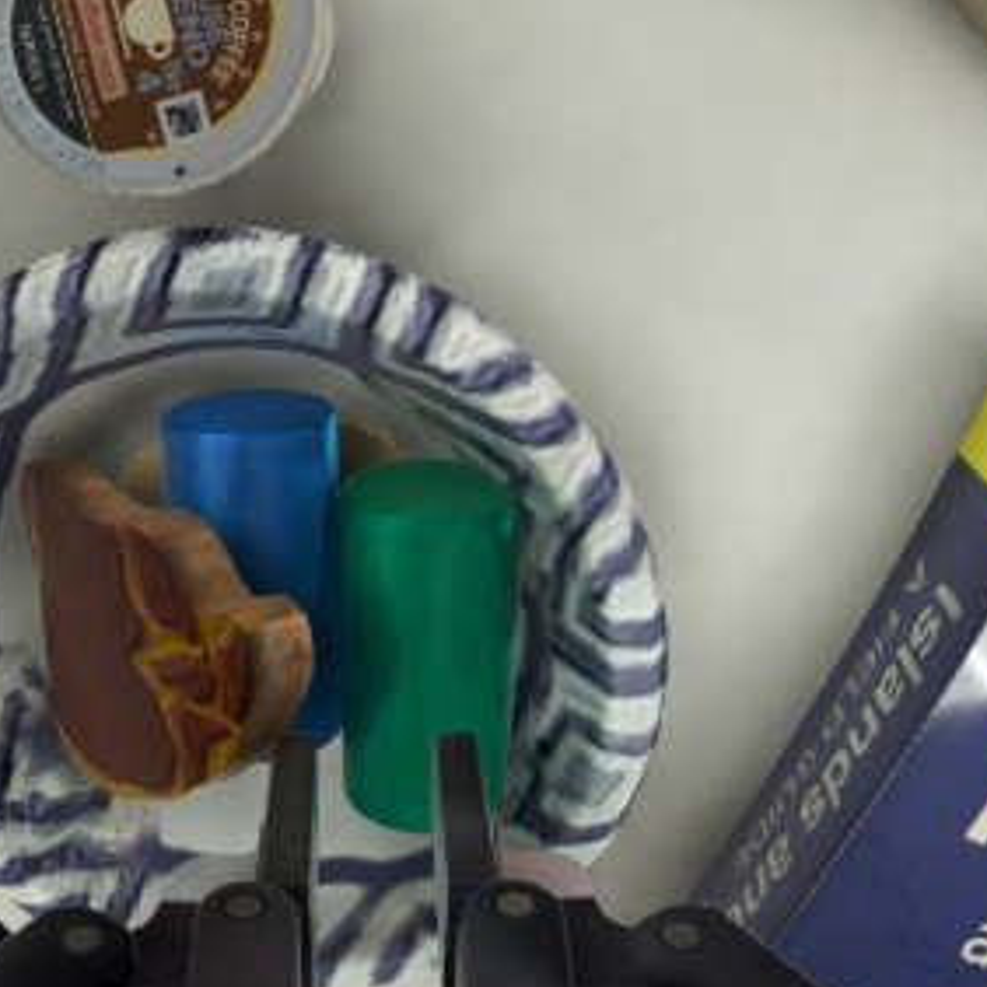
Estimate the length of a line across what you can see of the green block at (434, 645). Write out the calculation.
Actual size ≈ 3.0 cm
Edge pixels: (339, 645), (518, 645)
Apparent size = 518 - 339 = 179 px
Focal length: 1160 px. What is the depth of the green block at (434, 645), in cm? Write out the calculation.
Distance from the camera = focal length · actual size / apparent size = 1160 · 3.0 / 179 = 19.4 cm
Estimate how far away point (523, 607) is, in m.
0.209
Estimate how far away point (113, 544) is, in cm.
18.4
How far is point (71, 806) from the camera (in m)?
0.233
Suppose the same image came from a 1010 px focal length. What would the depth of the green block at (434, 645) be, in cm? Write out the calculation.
Distance from the camera = focal length · actual size / apparent size = 1010 · 3.0 / 179 = 16.9 cm
